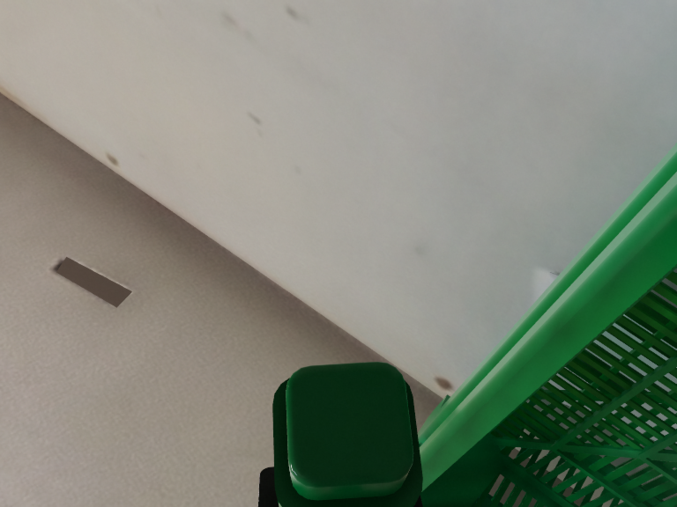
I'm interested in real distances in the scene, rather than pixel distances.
Query: Find the distance between pixel 621,220 and pixel 653,439.
Result: Around 18 cm.
Query: What's the length of the vector from pixel 532,475 to pixel 665,382?
Result: The distance is about 12 cm.
Query: Which has more distance from the camera: pixel 665,382 or pixel 621,286?
Result: Pixel 665,382, by depth.
Query: How far away from the viewer does pixel 649,311 sit?
Result: The depth is 28 cm.
Query: Estimate the distance between the camera and pixel 532,475.
Result: 36 cm from the camera.
Query: Pixel 621,220 closer than 9 cm to the lens? (Y/N)
Result: N
Query: What's the range from the camera to pixel 653,439?
Result: Roughly 34 cm.
Query: Pixel 621,286 to pixel 649,311, how far?
Result: Straight line: 13 cm.
